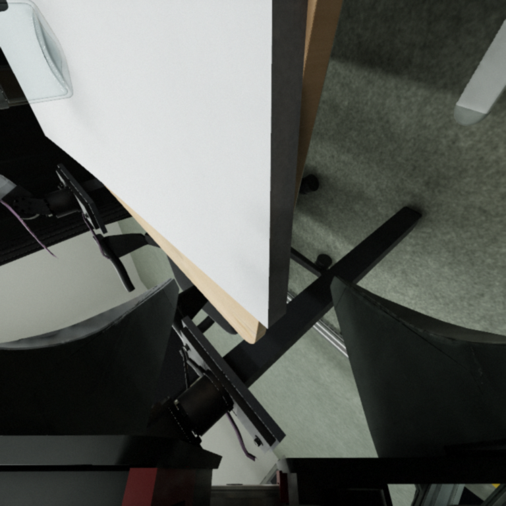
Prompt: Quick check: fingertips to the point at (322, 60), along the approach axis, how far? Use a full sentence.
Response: Only counting the approach direction, the point at (322, 60) is forward of the fingertip plane by 6 centimeters.

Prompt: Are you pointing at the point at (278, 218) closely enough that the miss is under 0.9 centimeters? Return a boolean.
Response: False

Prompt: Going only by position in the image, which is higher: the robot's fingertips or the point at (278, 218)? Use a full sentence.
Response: The point at (278, 218) is higher in the image.

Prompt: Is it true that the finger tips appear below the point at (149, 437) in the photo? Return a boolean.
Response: False.

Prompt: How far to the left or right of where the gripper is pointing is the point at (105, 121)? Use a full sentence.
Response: The lateral move that lines the hand up with the point at (105, 121) is 16 centimeters to the left.

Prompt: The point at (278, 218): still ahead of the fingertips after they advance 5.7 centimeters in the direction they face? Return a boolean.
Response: False

